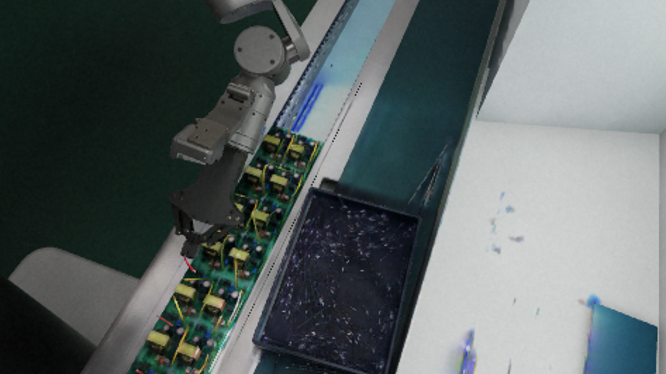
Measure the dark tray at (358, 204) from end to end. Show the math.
Actual span: about 23.5 cm
Edges: (318, 363), (362, 201)
Span in pixels = sqrt((362 - 318)^2 + (363 - 201)^2) = 168 px
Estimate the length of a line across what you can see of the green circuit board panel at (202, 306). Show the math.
Actual span: about 8.8 cm
Edges: (174, 292), (234, 322)
Span in pixels = sqrt((234 - 174)^2 + (322 - 292)^2) = 67 px
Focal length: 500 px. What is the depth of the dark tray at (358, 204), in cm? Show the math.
Distance from the camera = focal length * actual span / span in pixels = 500 * 23.5 / 168 = 69.9 cm
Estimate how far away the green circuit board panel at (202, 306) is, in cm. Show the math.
Distance from the camera = focal length * actual span / span in pixels = 500 * 8.8 / 67 = 65.7 cm
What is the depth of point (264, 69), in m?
0.578
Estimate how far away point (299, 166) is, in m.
0.788
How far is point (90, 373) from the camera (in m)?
0.598
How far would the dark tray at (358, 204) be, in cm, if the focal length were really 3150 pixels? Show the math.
Distance from the camera = focal length * actual span / span in pixels = 3150 * 23.5 / 168 = 440.6 cm
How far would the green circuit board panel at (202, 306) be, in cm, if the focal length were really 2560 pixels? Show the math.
Distance from the camera = focal length * actual span / span in pixels = 2560 * 8.8 / 67 = 336.2 cm
